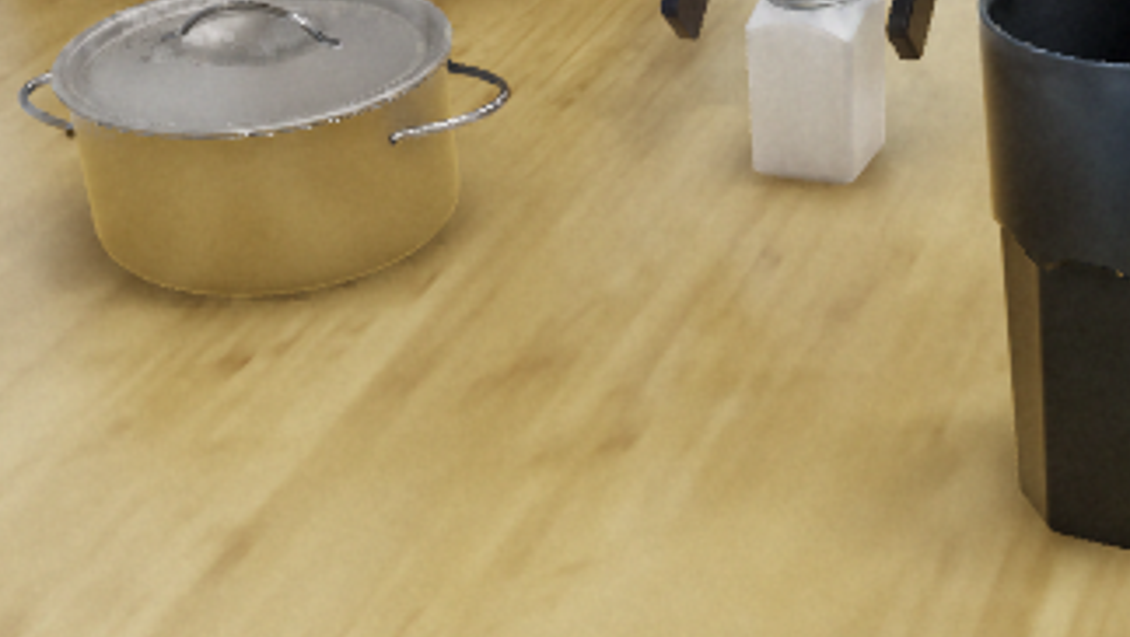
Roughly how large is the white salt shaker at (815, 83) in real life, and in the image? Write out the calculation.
Real span ~ 5.7 cm
Endpoints: (815, 10), (815, 182)
Span in the image = 182 - 10 = 172 px
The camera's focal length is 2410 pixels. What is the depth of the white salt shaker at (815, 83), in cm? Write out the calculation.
Depth = focal length * real span / span in the image = 2410 * 5.7 / 172 = 79.9 cm
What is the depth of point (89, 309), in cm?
72.0
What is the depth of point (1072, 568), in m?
0.587
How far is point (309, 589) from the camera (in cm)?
59.3
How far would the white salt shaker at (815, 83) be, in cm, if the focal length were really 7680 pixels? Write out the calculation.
Depth = focal length * real span / span in the image = 7680 * 5.7 / 172 = 254.5 cm
